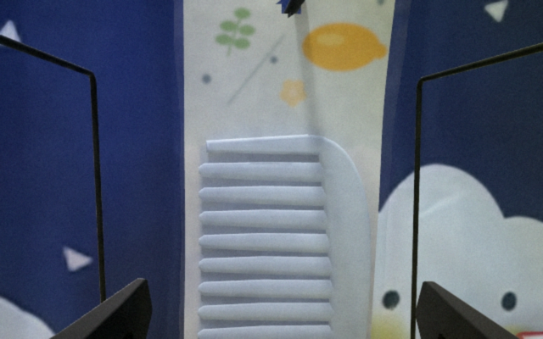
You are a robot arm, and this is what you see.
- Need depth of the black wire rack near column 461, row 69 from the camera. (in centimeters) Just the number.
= 20.8
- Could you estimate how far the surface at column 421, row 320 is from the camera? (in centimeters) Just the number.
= 10.7
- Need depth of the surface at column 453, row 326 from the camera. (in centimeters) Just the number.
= 8.8
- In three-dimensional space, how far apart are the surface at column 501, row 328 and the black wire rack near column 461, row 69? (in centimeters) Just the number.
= 17.0
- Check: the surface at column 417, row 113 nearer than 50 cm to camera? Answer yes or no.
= Yes.
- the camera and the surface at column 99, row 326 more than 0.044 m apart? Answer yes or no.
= Yes.
